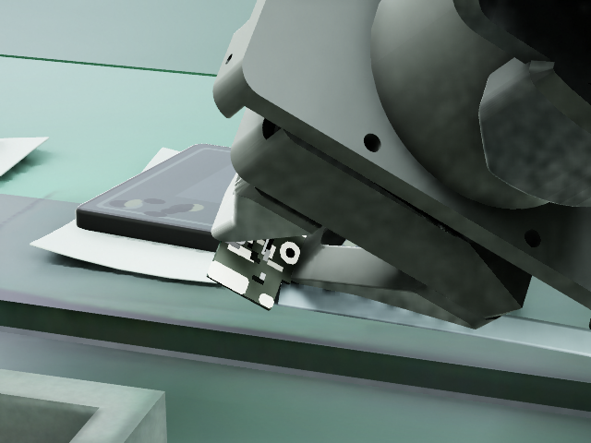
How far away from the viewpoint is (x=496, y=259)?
0.383 meters

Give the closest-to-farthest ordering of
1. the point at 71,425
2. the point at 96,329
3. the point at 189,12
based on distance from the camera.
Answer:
1. the point at 71,425
2. the point at 96,329
3. the point at 189,12

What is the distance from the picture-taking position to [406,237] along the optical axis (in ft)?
1.243

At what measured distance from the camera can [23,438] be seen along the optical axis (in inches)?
23.00

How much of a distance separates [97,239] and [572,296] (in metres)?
0.689

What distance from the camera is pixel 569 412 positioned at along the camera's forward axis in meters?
0.874

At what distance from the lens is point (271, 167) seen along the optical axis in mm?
366

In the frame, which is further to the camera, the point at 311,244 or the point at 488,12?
the point at 311,244

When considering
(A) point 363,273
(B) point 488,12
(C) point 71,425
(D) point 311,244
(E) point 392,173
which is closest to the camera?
(B) point 488,12

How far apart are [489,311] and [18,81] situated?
1049mm

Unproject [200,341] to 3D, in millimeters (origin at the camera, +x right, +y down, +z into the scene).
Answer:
(-49, 62, 934)

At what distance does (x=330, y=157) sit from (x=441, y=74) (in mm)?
29

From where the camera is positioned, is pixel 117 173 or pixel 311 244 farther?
pixel 117 173

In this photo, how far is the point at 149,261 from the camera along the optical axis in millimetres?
1011

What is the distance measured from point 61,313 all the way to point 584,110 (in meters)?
0.663

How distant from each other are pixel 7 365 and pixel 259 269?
446 millimetres

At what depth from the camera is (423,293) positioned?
1.282 ft

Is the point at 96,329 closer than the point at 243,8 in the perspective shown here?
Yes

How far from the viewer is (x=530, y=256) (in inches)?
14.50

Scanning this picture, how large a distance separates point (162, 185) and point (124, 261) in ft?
0.327

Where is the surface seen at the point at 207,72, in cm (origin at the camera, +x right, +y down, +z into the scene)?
(-6.9, -11.7, 142.1)

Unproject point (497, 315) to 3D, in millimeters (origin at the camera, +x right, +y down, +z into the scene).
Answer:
(43, 20, 391)

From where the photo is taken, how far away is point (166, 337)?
0.940 m
